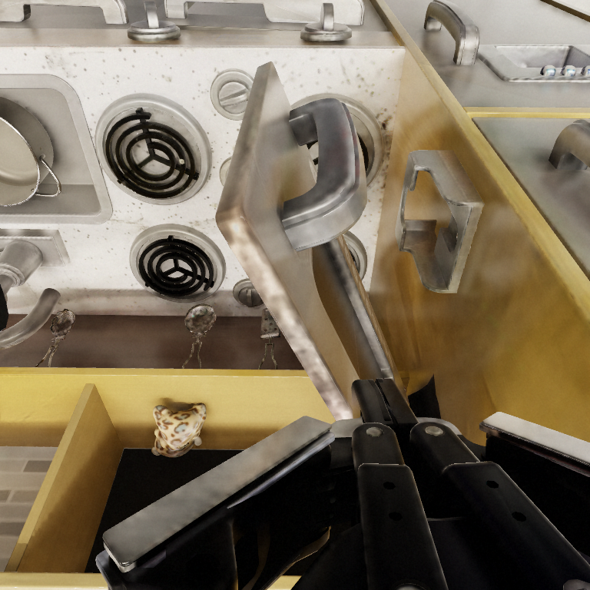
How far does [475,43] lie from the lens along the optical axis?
1.403 feet

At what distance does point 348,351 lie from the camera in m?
0.263

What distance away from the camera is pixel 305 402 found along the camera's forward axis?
0.460 metres

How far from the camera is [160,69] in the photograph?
48.2 centimetres

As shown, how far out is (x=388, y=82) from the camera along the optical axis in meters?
0.488

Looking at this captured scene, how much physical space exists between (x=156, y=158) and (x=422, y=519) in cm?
52.9

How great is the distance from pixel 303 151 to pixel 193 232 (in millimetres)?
376

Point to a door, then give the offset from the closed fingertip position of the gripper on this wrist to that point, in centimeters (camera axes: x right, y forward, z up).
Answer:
(308, 266), offset (-2.3, 2.2, 5.1)

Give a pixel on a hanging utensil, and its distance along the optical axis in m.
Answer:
(195,319), 0.634 m

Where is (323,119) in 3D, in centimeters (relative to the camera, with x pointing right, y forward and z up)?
(1.4, 21.7, 8.3)

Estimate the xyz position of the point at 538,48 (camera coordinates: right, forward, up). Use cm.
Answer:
(25.9, 48.7, 26.3)

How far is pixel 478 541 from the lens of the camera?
0.086 metres

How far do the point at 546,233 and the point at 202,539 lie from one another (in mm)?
198

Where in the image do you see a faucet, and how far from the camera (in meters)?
[10,336], 0.485 meters

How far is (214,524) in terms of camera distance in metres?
0.087

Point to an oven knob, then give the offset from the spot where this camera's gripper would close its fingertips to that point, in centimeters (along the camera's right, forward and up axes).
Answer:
[326,10], offset (0.4, 30.9, 33.7)

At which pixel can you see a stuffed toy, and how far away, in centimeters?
[176,439], 43.1 centimeters

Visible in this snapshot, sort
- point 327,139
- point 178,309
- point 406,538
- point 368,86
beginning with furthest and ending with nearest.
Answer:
1. point 178,309
2. point 368,86
3. point 327,139
4. point 406,538

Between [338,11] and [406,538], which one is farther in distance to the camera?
[338,11]

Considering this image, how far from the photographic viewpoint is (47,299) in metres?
0.517

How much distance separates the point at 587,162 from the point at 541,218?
4.7 cm

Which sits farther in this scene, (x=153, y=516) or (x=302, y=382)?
(x=302, y=382)
